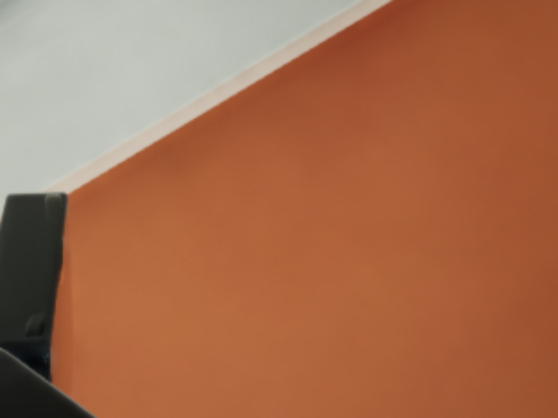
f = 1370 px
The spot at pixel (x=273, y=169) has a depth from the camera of 59.6 cm.
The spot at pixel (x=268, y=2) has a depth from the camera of 62.0 cm.
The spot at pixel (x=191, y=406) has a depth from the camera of 54.9 cm.
